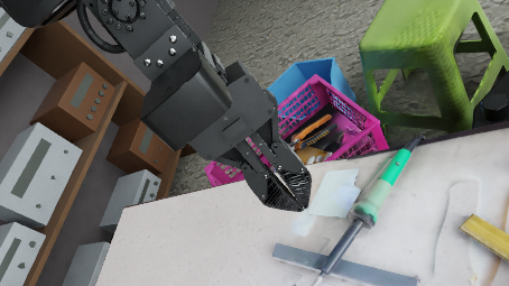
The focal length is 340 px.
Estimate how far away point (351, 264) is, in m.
0.377
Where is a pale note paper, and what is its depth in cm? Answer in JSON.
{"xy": [335, 191], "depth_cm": 44.9}
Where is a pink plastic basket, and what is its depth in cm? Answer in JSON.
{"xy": [375, 135], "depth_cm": 75.5}
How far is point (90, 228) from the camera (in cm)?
183.5
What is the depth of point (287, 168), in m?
0.345
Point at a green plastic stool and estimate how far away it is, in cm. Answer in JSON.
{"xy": [428, 25], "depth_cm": 96.3}
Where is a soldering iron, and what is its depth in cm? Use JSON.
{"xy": [369, 204], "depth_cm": 38.3}
